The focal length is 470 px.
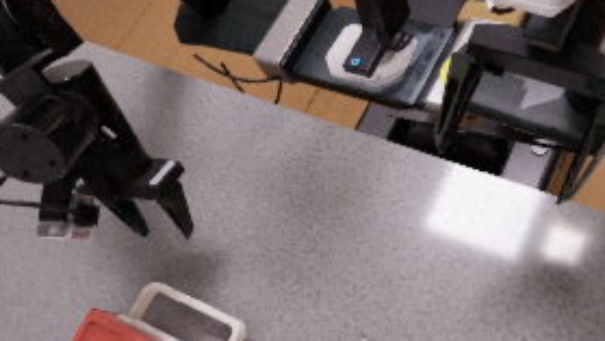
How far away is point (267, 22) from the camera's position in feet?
2.73

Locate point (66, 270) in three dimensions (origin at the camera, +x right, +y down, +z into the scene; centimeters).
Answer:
(-31.4, 14.6, 75.1)

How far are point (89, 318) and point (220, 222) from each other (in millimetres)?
181

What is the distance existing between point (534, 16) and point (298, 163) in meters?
0.42

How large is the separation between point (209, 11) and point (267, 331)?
56.2 cm

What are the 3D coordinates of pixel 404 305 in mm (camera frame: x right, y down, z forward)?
(120, 152, 508)

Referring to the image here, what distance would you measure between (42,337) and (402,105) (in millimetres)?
583

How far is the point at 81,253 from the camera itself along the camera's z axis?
0.75 m

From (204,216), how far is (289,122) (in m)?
0.17

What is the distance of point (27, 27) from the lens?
471 millimetres

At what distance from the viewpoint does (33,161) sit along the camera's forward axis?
447mm

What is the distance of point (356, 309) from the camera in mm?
531

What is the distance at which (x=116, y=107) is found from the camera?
1.724 feet

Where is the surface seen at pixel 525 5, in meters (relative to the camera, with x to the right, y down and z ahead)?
(0.119, -0.086, 0.234)

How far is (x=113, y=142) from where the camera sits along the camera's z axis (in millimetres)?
522

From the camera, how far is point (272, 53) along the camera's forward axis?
79.7 centimetres

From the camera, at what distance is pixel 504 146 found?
1101mm

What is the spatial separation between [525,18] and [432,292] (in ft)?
1.02
